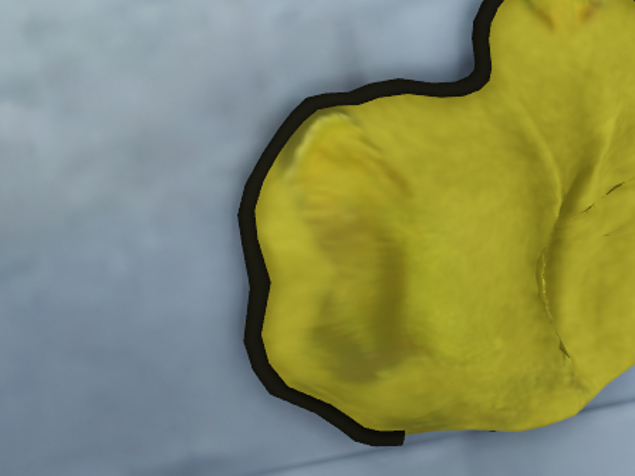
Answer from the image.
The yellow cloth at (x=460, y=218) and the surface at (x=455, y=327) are 40 mm apart.
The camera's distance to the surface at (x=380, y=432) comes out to 346 mm.
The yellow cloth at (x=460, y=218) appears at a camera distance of 317 mm.
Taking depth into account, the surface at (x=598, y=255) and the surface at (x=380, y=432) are 110 mm apart.
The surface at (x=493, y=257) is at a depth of 318 mm.
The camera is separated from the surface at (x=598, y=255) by 325 mm.
